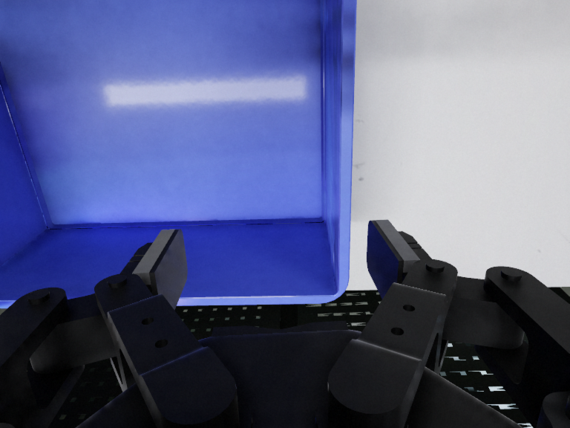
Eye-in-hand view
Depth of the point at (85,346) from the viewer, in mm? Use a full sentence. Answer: In this image, the depth of the point at (85,346) is roughly 104 mm.
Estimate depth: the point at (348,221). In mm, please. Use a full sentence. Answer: The estimated depth of the point at (348,221) from the camera is 350 mm.
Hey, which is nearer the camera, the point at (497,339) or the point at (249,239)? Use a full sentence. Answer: In the comparison between the point at (497,339) and the point at (249,239), the closer to the camera is the point at (497,339).
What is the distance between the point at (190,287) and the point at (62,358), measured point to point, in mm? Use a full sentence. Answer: The point at (190,287) and the point at (62,358) are 307 mm apart.
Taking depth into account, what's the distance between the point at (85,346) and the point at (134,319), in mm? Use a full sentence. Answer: The segment joining the point at (85,346) and the point at (134,319) has a length of 32 mm.
